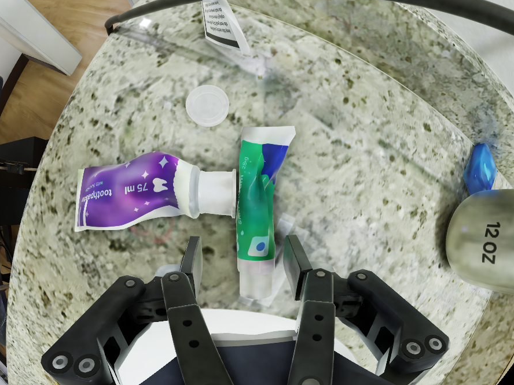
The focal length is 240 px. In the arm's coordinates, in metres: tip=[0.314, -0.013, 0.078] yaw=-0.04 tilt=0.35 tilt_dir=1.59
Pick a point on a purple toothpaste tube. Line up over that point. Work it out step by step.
Purple toothpaste tube: pixel (112, 210)
Where the gripper would land: (242, 246)
Gap right in the picture: about -0.087 m
Gap up in the picture: about 0.023 m
Picture right, in the arm's axes = (cos(yaw), sin(yaw)) = (cos(-0.04), sin(-0.04)) = (0.999, -0.040)
Picture up, in the arm's axes = (-sin(yaw), cos(yaw)) = (0.040, 0.999)
Move = gap right * picture right + gap up * picture up = -0.087 * (0.999, -0.040) + 0.023 * (0.040, 0.999) = (-0.086, 0.026) m
Goal = tip + move = (0.314, -0.013) + (-0.086, 0.026) = (0.228, 0.013) m
Length of the move = sqrt((-0.086)^2 + 0.026^2) = 0.090 m
Lined up to begin with (within 0.02 m)? 0.090 >= 0.02, so no
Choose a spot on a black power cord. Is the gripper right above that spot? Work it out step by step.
Black power cord: pixel (218, 33)
Where the gripper would land: (242, 246)
Gap right in the picture: about -0.016 m
Gap up in the picture: about 0.142 m
Picture right, in the arm's axes = (cos(yaw), sin(yaw)) = (cos(-0.04), sin(-0.04)) = (0.999, -0.040)
Picture up, in the arm's axes = (-sin(yaw), cos(yaw)) = (0.040, 0.999)
Move = gap right * picture right + gap up * picture up = -0.016 * (0.999, -0.040) + 0.142 * (0.040, 0.999) = (-0.010, 0.142) m
Goal = tip + move = (0.314, -0.013) + (-0.010, 0.142) = (0.304, 0.129) m
Length of the move = sqrt((-0.010)^2 + 0.142^2) = 0.142 m
Lined up (within 0.02 m)? 0.142 >= 0.02, so no
